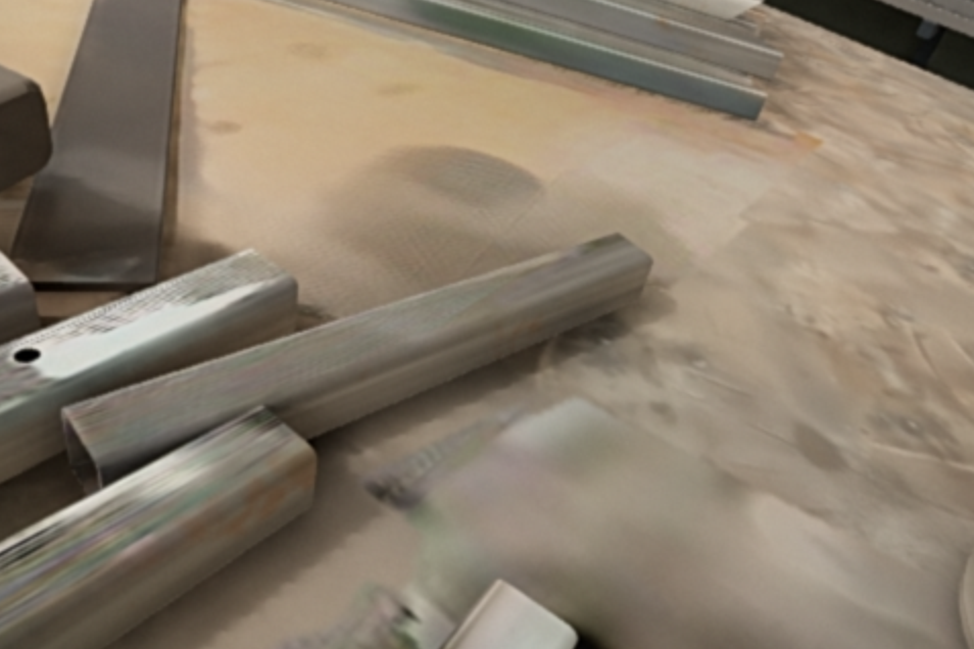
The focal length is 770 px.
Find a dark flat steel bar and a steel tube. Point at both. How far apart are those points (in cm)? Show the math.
Dark flat steel bar: pixel (125, 52), depth ≈ 25.0 cm
Steel tube: pixel (94, 576), depth ≈ 10.1 cm
Offset in the image plane ≈ 14.4 cm
Depth offset = 25.0 - 10.1 = 14.9 cm
Straight-line distance = √(offset in the image plane² + depth offset²) = √(14.4² + 14.9²) = 20.7 cm
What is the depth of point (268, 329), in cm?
16.1
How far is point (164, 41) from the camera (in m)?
0.263
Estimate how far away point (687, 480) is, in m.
0.167
